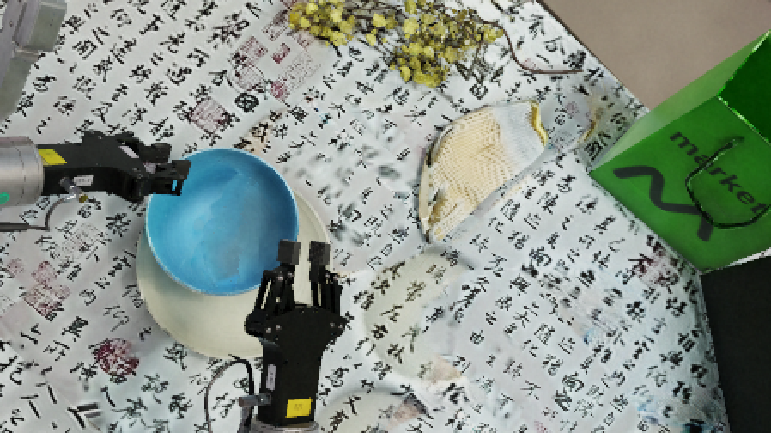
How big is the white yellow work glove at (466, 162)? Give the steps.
True span ≈ 18.0 cm
Edges: (419, 203), (538, 102)
Span in pixels = √((538 - 419)² + (203 - 102)²) = 156 px
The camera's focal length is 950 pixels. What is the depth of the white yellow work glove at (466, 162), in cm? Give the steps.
Distance = focal length · true span / span in pixels = 950 · 18.0 / 156 = 109.6 cm
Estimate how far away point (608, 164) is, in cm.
107.2
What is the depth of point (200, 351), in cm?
96.3
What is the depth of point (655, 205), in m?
1.08
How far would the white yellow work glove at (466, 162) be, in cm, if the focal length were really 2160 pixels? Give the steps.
Distance = focal length · true span / span in pixels = 2160 · 18.0 / 156 = 249.2 cm
